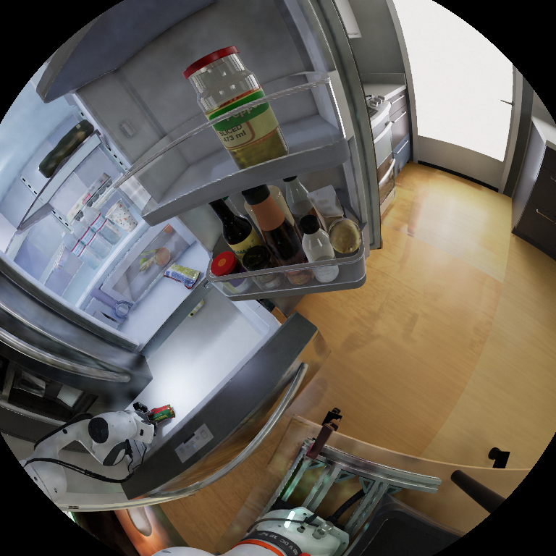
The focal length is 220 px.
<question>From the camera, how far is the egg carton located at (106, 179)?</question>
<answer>It's roughly 0.615 m from the lens.</answer>
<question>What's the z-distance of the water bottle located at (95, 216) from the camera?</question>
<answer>0.576 m.</answer>
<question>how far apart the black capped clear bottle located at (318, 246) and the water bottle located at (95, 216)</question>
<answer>About 0.773 m, straight-line.</answer>
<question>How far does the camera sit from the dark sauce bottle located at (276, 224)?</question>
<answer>Approximately 0.337 m.</answer>
